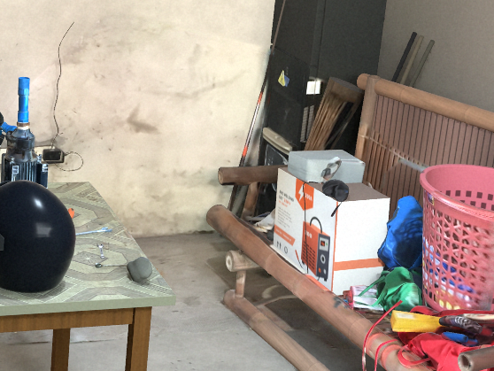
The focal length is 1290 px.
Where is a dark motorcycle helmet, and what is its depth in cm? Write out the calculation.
Location: (24, 221)
Endpoints: (14, 181), (30, 293)
Apparent size = sqrt((30 - 14)^2 + (293 - 181)^2) = 113 px
Actual size: about 29.4 cm
Depth = focal length * actual size / apparent size = 1290 * 29.4 / 113 = 335.6 cm
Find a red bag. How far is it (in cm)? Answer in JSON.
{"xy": [451, 336], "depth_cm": 400.4}
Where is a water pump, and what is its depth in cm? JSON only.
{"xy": [19, 161], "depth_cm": 384.8}
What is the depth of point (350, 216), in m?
4.536
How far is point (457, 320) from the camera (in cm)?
402.3
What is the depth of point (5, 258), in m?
3.312
